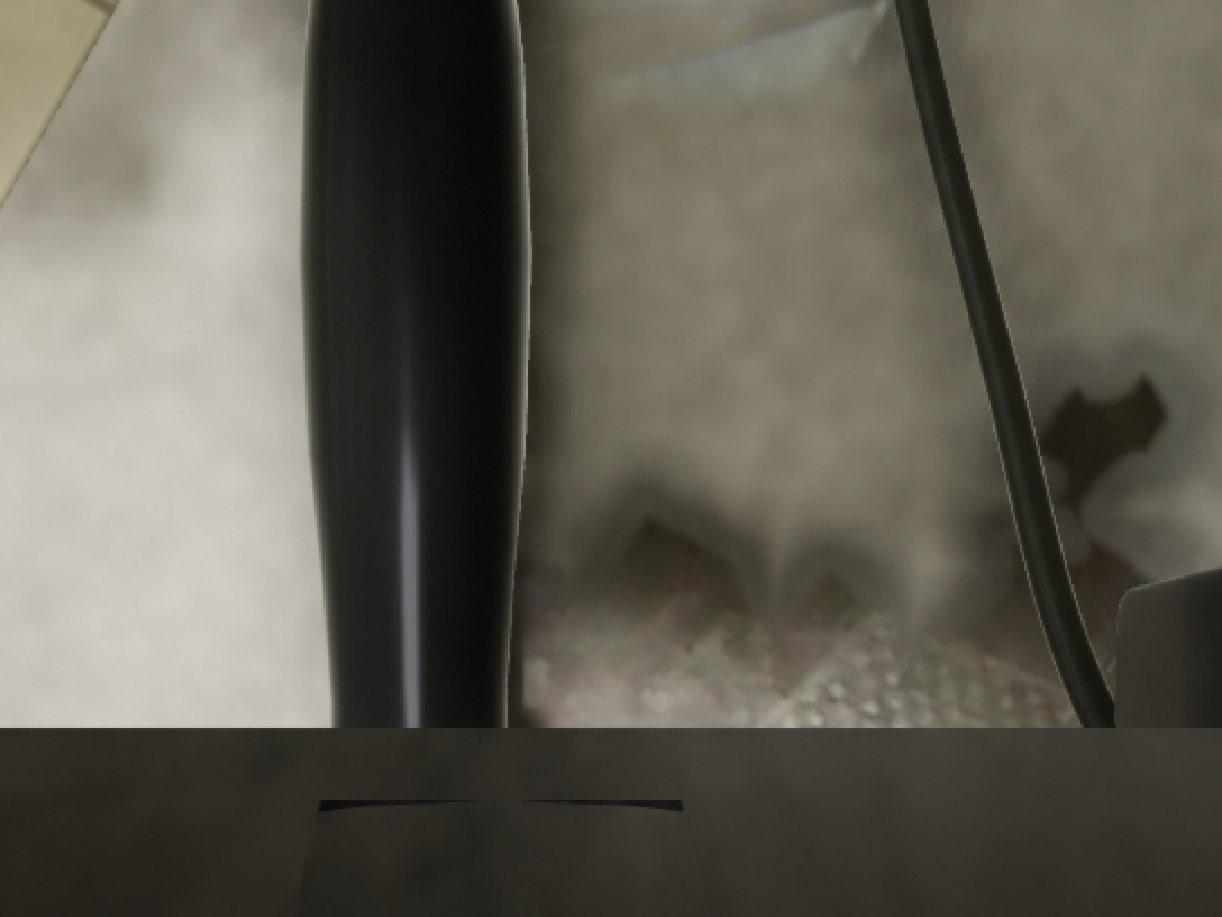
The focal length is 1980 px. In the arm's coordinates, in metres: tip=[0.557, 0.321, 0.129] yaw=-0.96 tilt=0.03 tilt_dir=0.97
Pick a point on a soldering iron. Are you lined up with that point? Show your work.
Soldering iron: pixel (403, 219)
Spot straight below the gripper: (502, 482)
Gap right in the image ≈ -0.010 m
Gap up in the image ≈ 0.026 m
Image right, in the arm's axes = (cos(yaw), sin(yaw)) = (cos(-0.96), sin(-0.96)) = (0.574, -0.819)
Image up, in the arm's axes = (-sin(yaw), cos(yaw)) = (0.819, 0.574)
Move = gap right * image right + gap up * image up = -0.010 * (0.574, -0.819) + 0.026 * (0.819, 0.574) = (0.016, 0.023) m
New position = tip + move = (0.557, 0.321) + (0.016, 0.023) = (0.573, 0.344) m
Length of the move = sqrt(0.016^2 + 0.023^2) = 0.028 m
Lined up (within 0.02 m)? 0.028 >= 0.02, so no
